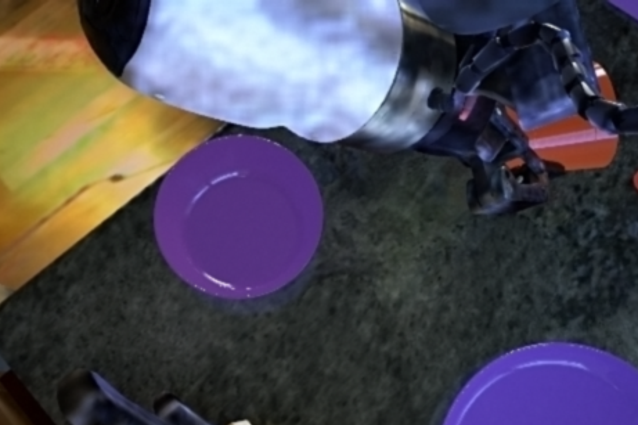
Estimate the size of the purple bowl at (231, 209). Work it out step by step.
Real size: about 12.0 cm
Edge pixels: (153, 216), (322, 216)
Size in the image = 322 - 153 = 169 px
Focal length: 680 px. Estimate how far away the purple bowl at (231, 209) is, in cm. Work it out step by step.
Distance from the camera = focal length * real size / size in the image = 680 * 12.0 / 169 = 48.3 cm
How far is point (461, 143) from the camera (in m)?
0.401
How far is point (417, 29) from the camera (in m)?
0.326
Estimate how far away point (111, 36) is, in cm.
25.7
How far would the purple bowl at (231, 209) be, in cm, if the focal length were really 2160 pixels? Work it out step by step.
Distance from the camera = focal length * real size / size in the image = 2160 * 12.0 / 169 = 153.4 cm
